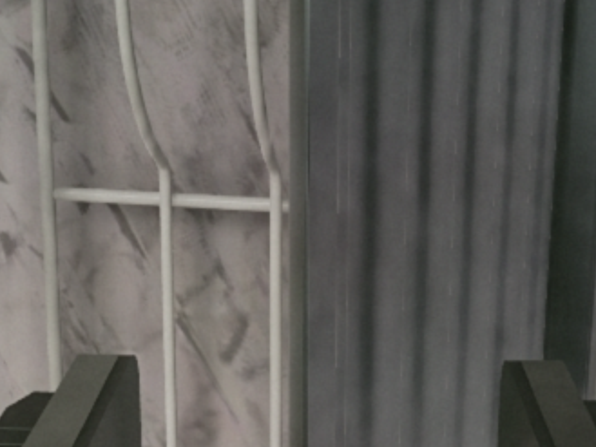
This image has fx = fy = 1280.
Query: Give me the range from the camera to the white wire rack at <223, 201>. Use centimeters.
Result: approximately 32.1 cm
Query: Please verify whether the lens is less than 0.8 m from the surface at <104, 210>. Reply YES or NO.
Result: YES
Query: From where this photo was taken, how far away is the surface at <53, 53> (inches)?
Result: approximately 13.4 in
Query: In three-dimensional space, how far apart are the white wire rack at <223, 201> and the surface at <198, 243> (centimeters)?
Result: approximately 2.8 cm
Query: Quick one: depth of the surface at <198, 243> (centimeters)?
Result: approximately 34.5 cm
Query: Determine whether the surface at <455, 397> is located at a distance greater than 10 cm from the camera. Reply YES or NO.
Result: YES
